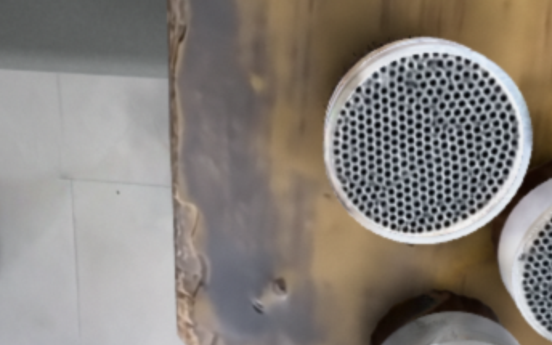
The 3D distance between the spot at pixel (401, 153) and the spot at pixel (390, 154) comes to 0.5 cm.
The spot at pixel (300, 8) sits 27.7 cm from the camera.
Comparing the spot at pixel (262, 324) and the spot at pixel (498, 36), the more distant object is the spot at pixel (262, 324).
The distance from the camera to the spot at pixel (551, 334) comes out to 26.8 cm.
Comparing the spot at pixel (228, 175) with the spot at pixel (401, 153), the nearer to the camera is the spot at pixel (401, 153).
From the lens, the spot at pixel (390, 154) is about 24.4 cm away.
